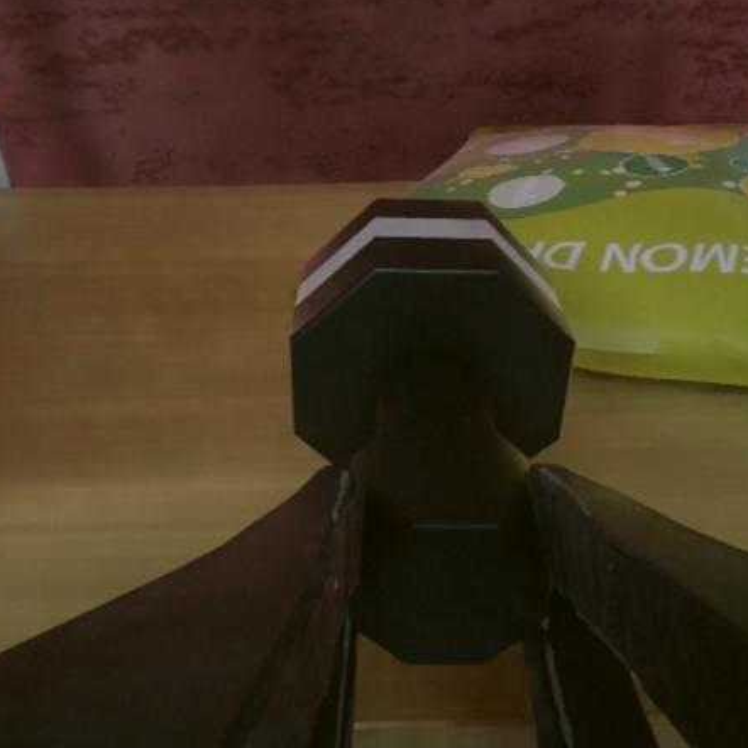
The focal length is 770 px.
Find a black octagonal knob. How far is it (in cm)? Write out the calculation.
Pixel: (484, 366)
Edges: (292, 429), (561, 435)
Size in pixels = √((561 - 292)² + (435 - 429)²) = 269 px
Physical size ≈ 4.0 cm
Distance from the camera = focal length × physical size / size in pixels = 770 × 4.0 / 269 = 11.4 cm
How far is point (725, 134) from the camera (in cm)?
22.3
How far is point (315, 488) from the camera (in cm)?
7.9
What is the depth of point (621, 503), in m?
0.070
